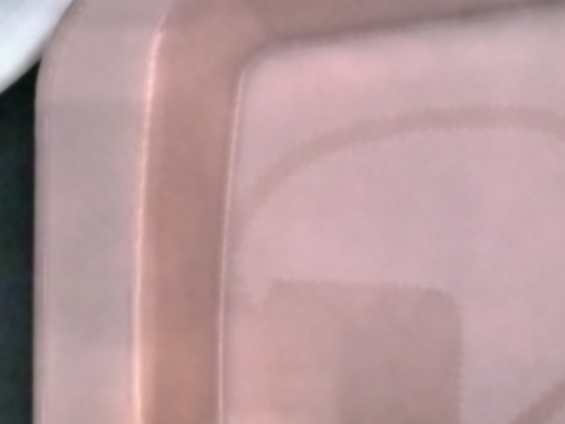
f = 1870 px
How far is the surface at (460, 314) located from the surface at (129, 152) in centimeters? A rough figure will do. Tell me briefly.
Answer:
The surface at (460, 314) and the surface at (129, 152) are 4 cm apart.
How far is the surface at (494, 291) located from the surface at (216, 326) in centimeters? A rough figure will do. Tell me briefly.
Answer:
The surface at (494, 291) and the surface at (216, 326) are 3 cm apart.
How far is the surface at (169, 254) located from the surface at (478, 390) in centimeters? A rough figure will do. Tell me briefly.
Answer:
The surface at (169, 254) and the surface at (478, 390) are 4 cm apart.
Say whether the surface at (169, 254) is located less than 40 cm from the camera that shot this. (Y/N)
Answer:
Y.
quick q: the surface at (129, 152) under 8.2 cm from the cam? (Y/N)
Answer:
N.
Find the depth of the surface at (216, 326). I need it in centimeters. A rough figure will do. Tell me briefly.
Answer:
From where the picture was taken, the surface at (216, 326) is about 21 cm away.
